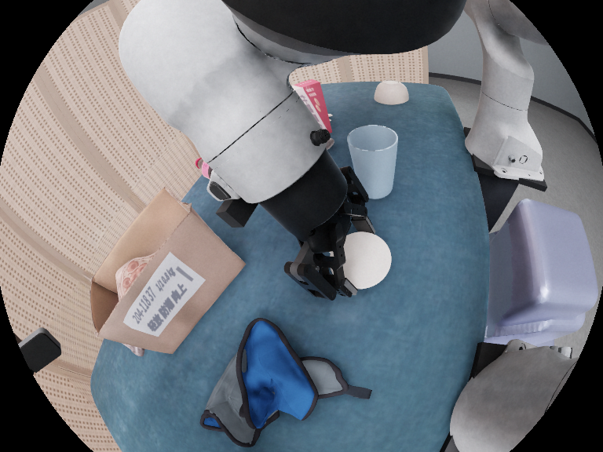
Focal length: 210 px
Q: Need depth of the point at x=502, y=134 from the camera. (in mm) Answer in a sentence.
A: The point at x=502, y=134 appears at a camera distance of 243mm.
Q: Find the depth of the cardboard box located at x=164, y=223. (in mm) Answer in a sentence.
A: The distance from the camera to the cardboard box located at x=164, y=223 is 334mm.
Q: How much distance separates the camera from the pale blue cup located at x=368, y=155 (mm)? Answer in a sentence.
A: Seen from the camera, the pale blue cup located at x=368, y=155 lies at a depth of 276mm.
